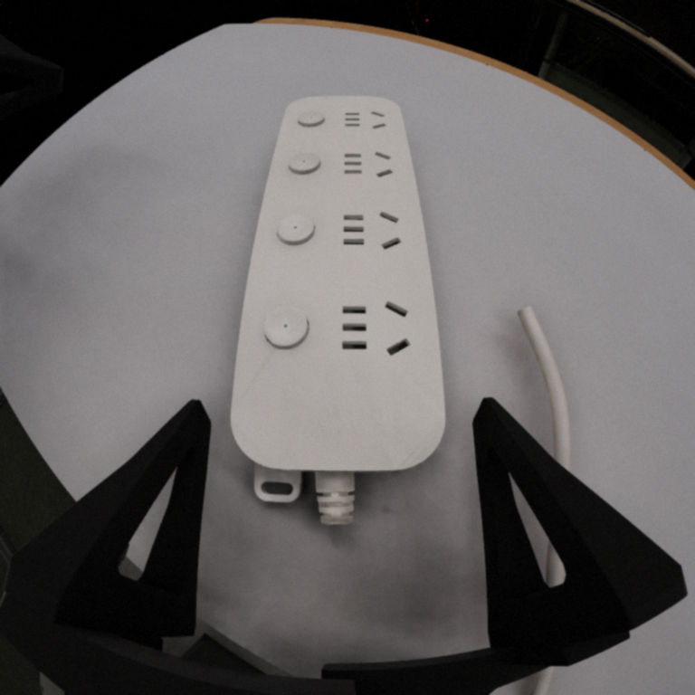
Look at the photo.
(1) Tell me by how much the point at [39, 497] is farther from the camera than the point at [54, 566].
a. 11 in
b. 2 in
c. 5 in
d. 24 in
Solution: d. 24 in
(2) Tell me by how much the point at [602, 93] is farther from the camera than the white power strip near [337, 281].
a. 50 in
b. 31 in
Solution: b. 31 in
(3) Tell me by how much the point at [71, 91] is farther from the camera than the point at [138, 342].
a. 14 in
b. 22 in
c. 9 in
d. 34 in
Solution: b. 22 in
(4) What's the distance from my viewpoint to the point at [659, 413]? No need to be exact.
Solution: 5 in.
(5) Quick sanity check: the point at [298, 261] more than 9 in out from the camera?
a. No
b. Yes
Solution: a. No
